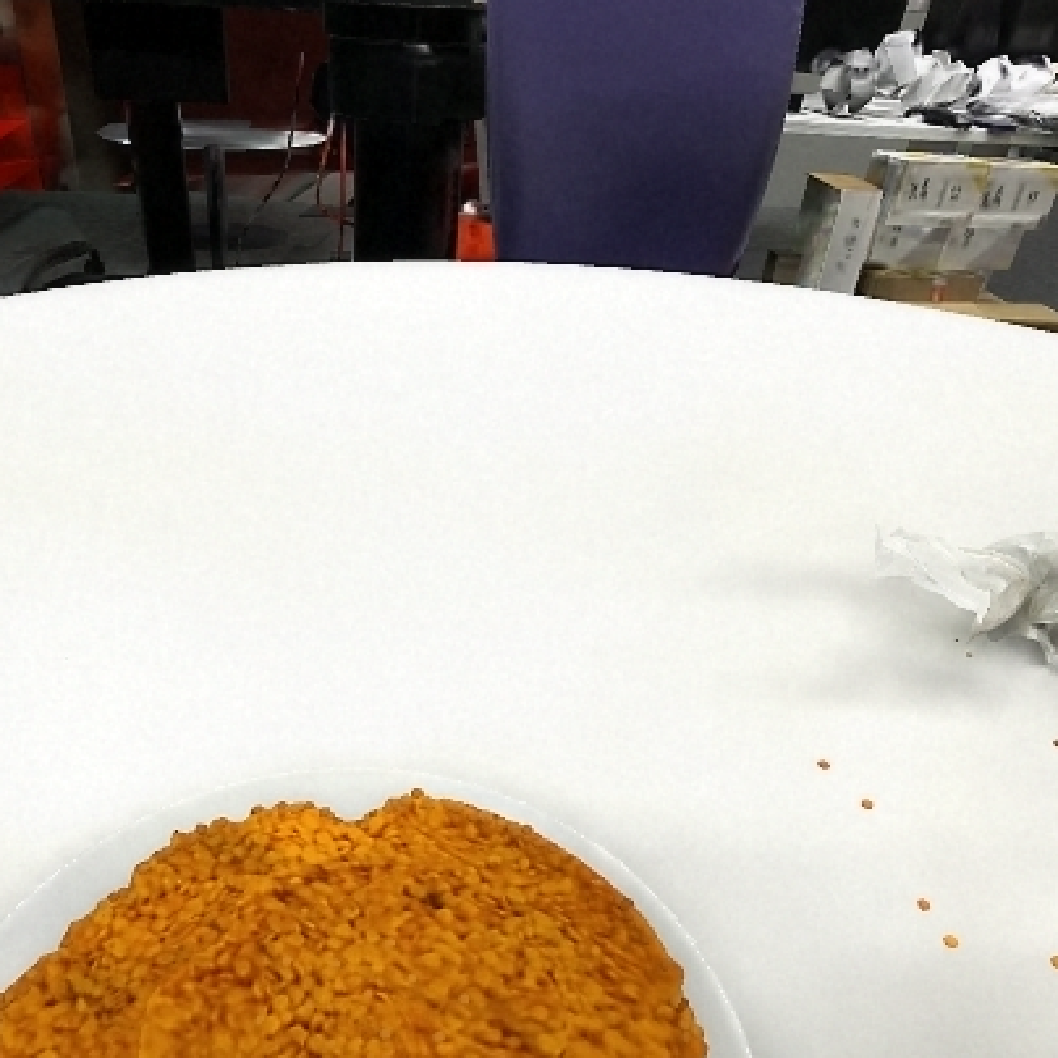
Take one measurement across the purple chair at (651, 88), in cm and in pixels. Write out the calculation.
Physical size: about 46.5 cm
Endpoints: (485, 80), (790, 96)
Apparent size = sqrt((790 - 485)^2 + (96 - 80)^2) = 305 px
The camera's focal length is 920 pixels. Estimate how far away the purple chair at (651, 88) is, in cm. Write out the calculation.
Distance = focal length * physical size / apparent size = 920 * 46.5 / 305 = 140.3 cm
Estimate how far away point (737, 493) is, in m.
0.48
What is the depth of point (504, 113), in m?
1.31
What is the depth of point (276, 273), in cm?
80.5
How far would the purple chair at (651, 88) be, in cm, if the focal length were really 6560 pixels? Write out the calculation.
Distance = focal length * physical size / apparent size = 6560 * 46.5 / 305 = 1000.1 cm
